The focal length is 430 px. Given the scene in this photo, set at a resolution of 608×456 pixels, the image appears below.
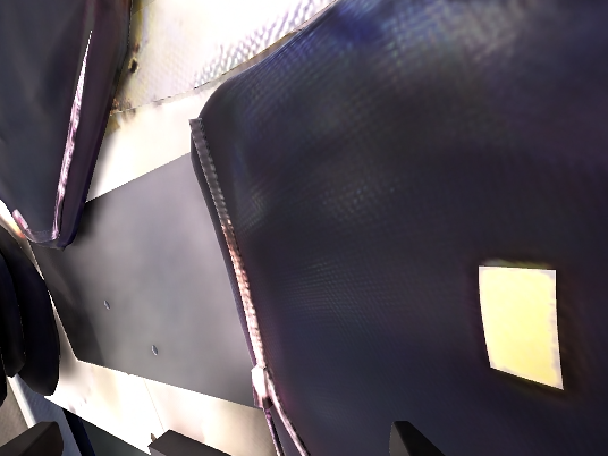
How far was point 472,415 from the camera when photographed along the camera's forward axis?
0.125 meters

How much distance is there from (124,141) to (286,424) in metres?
0.165

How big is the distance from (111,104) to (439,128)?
0.173 metres

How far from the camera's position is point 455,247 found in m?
0.110

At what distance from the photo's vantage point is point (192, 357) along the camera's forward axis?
25.6 centimetres

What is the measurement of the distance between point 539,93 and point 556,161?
0.014 meters

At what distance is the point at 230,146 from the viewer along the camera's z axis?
14.7 cm

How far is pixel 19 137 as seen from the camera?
0.921ft

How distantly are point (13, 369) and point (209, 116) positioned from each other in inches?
22.43

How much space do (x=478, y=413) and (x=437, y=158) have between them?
0.074 metres

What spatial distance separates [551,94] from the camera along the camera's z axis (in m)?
0.085

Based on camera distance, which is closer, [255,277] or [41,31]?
[255,277]

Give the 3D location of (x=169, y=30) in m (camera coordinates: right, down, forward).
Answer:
(-0.055, -0.080, 0.171)

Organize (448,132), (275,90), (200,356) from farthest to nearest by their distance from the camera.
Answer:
(200,356) → (275,90) → (448,132)

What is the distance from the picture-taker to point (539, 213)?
0.094 metres

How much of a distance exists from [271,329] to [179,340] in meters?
0.109

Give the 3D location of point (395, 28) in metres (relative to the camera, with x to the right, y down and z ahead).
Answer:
(0.020, -0.044, 0.095)

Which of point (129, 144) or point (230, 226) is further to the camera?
point (129, 144)

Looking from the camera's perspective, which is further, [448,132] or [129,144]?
[129,144]

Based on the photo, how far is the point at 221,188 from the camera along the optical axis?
0.162 m

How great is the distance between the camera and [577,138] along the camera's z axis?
0.085 m

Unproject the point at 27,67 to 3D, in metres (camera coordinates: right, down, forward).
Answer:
(-0.153, -0.089, 0.229)

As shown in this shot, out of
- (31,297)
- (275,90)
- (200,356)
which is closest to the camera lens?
(275,90)
